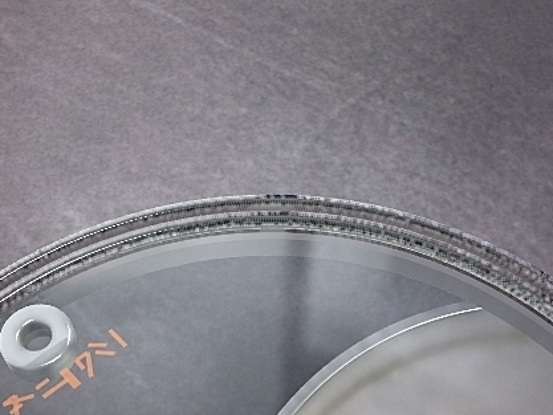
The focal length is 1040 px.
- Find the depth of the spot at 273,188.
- approx. 15.2 inches
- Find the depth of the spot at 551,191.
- approx. 15.2 inches
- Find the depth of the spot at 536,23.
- approx. 17.1 inches
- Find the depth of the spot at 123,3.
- approx. 17.4 inches
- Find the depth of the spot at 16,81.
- approx. 16.5 inches
